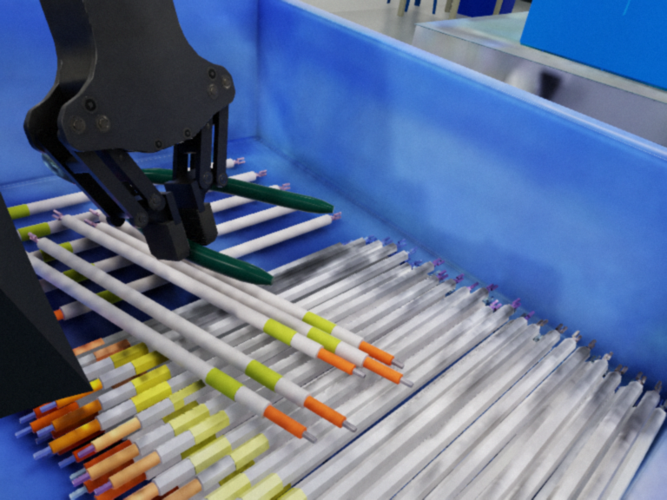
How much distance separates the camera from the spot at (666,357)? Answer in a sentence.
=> I'd say 11.5 inches.
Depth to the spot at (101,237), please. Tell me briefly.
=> 12.7 inches, roughly.
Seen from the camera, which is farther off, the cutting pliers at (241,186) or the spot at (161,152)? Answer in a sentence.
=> That's the spot at (161,152).
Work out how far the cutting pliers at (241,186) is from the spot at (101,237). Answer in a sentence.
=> It's about 3.7 inches.
